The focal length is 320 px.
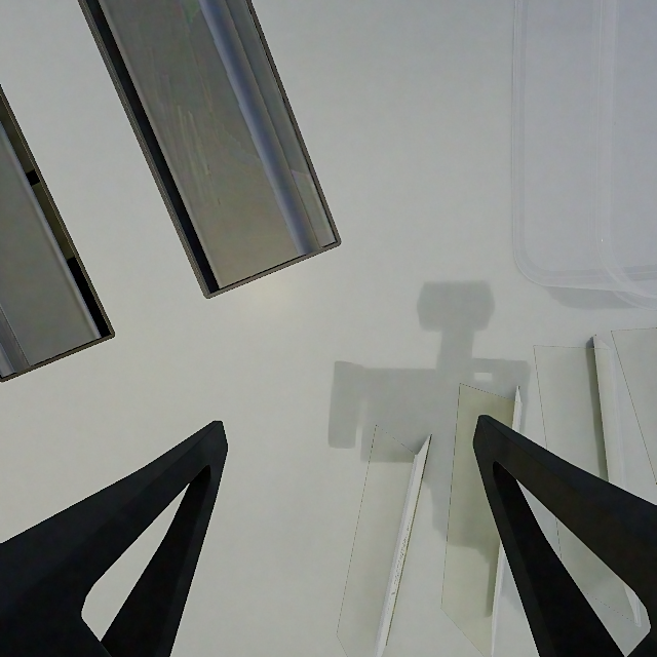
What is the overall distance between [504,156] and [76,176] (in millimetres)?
320

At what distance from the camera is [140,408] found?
26.7cm

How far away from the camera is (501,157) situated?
0.739 feet

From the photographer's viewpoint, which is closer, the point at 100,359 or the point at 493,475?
the point at 493,475

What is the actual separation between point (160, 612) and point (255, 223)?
8.72 inches

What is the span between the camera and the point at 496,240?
23.3 cm

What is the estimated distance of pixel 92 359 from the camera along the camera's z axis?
264mm

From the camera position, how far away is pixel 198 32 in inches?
8.92

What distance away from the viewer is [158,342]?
259 mm

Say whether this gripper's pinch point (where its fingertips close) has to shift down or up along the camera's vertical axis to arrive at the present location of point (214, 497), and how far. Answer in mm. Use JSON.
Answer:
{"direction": "down", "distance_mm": 19}

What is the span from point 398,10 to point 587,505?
296 mm

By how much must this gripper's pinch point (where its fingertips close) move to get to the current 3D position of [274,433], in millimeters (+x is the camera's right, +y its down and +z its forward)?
(-51, 51, 150)

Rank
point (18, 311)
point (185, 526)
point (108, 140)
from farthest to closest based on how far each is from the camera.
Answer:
point (18, 311), point (108, 140), point (185, 526)

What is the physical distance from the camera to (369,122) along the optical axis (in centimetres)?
22.8

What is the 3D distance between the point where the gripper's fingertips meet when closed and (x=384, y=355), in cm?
14.1

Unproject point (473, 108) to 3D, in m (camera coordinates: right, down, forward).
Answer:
(0.102, -0.154, 0.222)

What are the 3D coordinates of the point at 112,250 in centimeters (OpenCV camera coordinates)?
(-17.1, -6.1, 25.1)

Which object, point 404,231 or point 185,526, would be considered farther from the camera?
point 404,231

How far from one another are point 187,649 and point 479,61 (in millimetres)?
542

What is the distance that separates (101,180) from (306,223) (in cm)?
16.1

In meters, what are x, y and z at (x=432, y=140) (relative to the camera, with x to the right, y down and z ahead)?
(0.074, -0.134, 0.227)

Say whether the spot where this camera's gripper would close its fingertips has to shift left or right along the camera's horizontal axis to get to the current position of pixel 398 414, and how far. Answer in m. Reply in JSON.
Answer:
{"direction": "right", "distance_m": 0.050}

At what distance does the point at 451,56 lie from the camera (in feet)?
0.719

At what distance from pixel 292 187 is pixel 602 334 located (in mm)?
259

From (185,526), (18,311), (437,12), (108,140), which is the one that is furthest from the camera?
(18,311)

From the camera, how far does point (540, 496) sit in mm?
75

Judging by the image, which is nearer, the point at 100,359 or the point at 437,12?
the point at 437,12
